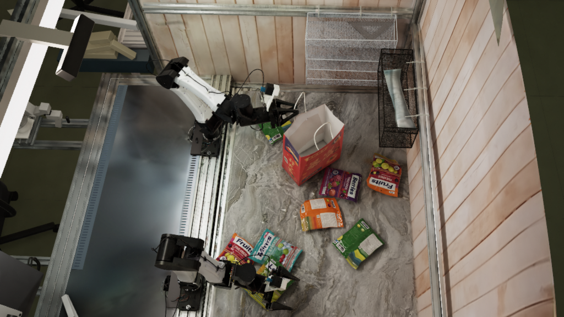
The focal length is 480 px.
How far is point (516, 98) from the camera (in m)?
0.975
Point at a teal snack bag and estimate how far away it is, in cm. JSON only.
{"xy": [265, 244], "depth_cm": 175.0}
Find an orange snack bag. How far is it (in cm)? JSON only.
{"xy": [322, 211], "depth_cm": 180.7}
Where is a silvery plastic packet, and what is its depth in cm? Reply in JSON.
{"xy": [401, 102], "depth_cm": 162.2}
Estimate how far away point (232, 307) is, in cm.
169.0
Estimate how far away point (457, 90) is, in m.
1.350
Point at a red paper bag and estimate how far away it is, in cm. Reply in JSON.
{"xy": [318, 146], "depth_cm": 196.7}
